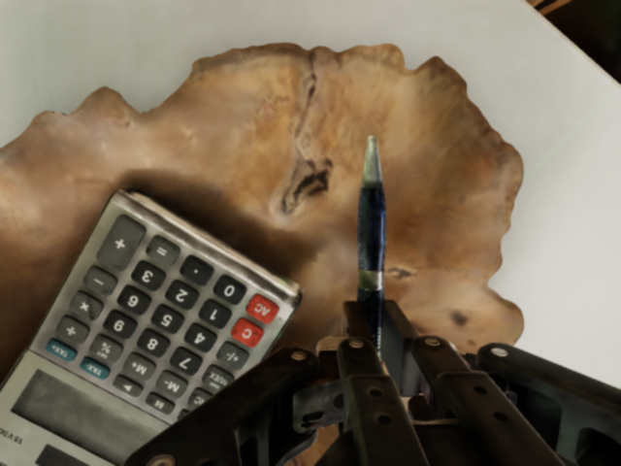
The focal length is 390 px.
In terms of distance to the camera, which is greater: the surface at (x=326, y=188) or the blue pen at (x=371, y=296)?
the surface at (x=326, y=188)
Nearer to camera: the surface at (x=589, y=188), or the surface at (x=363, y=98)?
the surface at (x=363, y=98)
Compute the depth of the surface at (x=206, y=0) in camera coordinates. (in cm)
19.2 cm
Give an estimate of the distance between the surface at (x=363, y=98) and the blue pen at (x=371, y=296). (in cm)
8.4 cm
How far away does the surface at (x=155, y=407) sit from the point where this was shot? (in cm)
19.0 cm
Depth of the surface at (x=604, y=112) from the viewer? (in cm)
21.1 cm
